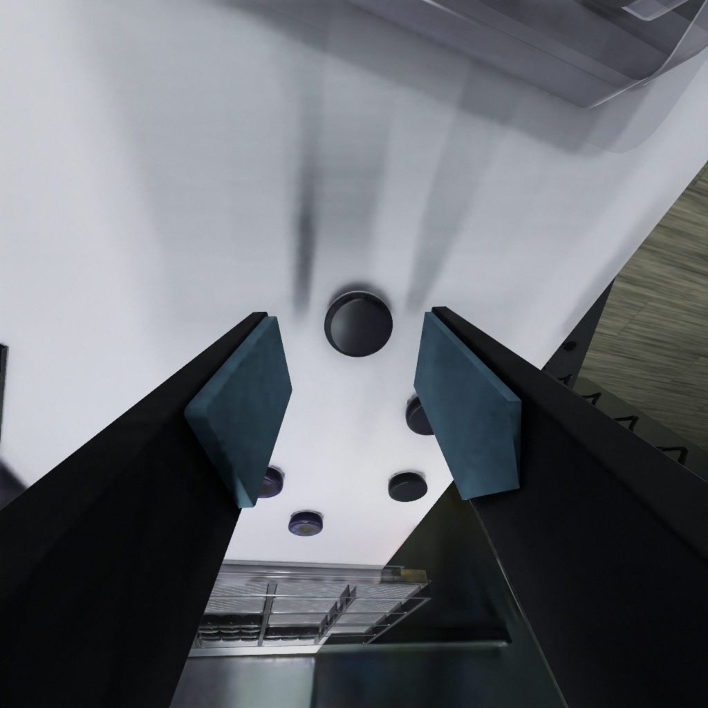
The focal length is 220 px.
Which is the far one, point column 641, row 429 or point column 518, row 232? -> point column 641, row 429
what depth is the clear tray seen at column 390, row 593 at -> approximately 26.9 centimeters
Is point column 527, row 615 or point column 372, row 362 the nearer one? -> point column 527, row 615
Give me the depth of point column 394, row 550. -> approximately 25.5 centimeters
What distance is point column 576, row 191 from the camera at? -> approximately 8.2 centimeters
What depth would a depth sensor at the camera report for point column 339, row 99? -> approximately 6.8 centimeters
